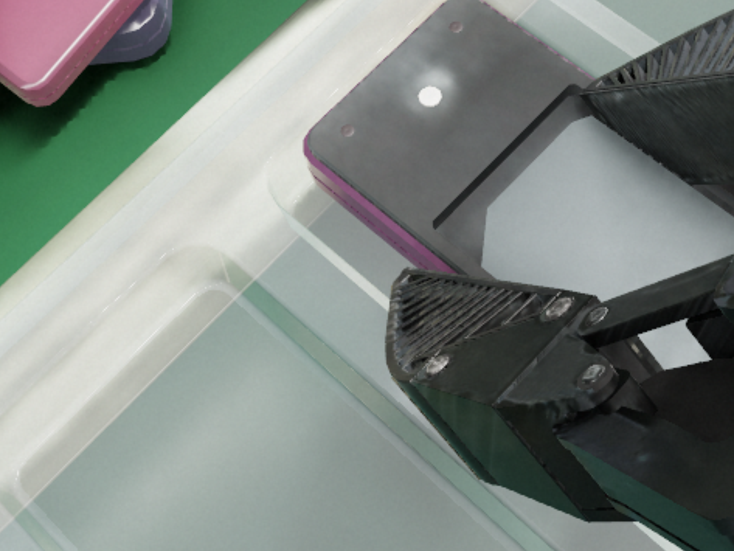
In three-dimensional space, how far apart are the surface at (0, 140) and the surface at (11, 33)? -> About 3.9 cm.
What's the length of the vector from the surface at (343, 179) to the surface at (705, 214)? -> About 7.3 cm.
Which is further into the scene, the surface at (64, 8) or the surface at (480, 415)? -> The surface at (64, 8).
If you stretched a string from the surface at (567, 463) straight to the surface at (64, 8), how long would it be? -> About 19.8 cm.
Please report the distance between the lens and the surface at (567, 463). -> About 19.9 cm.
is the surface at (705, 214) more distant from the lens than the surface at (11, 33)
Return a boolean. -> False
